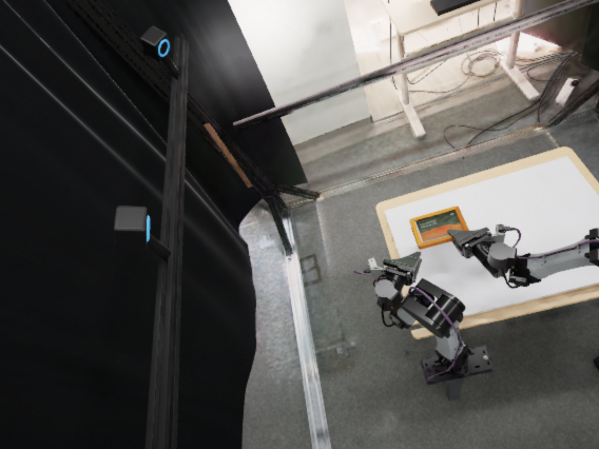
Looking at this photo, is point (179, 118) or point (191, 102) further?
point (191, 102)

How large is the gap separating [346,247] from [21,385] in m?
1.63

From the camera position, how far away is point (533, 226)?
51.11 inches

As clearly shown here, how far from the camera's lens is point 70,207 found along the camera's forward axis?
3.360 ft

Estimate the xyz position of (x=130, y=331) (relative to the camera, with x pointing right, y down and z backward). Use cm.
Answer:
(-54.7, 34.7, -120.0)

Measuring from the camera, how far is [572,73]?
2358 mm

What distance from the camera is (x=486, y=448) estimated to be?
145.7 cm

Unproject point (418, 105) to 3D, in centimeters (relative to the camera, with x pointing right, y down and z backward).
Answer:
(85.0, -84.7, -262.5)

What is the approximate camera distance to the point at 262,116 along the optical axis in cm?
187.8

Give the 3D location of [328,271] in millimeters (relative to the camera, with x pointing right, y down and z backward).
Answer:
(170, 274, -2129)

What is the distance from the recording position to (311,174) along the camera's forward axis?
2.59m

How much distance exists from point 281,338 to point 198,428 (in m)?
0.65

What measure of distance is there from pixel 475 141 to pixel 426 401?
1581mm

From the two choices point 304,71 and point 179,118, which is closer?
point 179,118

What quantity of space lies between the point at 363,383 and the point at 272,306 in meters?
0.67

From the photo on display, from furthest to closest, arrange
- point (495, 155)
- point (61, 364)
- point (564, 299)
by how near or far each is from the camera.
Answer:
point (495, 155) > point (564, 299) > point (61, 364)

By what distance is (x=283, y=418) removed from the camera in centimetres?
176.8

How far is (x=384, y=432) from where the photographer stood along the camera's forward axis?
1602mm

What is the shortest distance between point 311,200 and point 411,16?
1190mm

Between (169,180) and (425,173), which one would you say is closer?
(169,180)

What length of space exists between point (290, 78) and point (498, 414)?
6.828ft

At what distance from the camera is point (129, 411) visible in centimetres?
112.9

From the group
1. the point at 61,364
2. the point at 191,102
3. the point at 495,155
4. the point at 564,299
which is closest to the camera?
the point at 61,364
